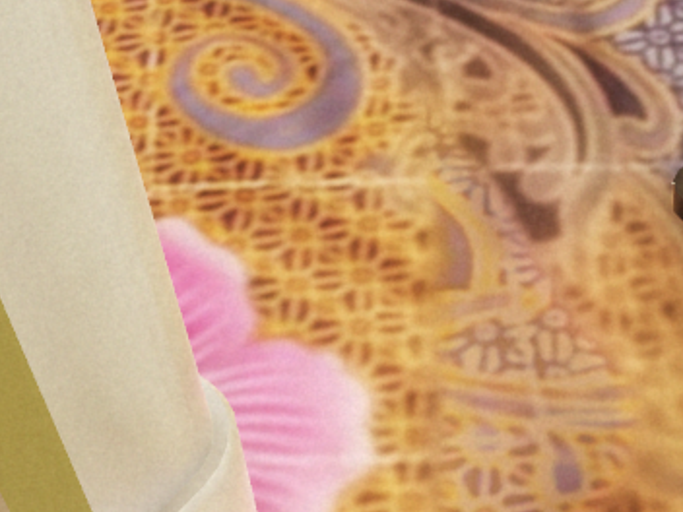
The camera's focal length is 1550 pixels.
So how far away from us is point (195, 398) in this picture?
Roughly 38.7 cm.
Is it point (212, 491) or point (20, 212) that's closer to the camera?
It's point (20, 212).
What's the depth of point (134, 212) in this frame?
33.2 cm from the camera.
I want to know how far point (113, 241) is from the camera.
Approximately 32.8 cm.
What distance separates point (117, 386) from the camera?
Point (117, 386) sits about 35.4 cm away.
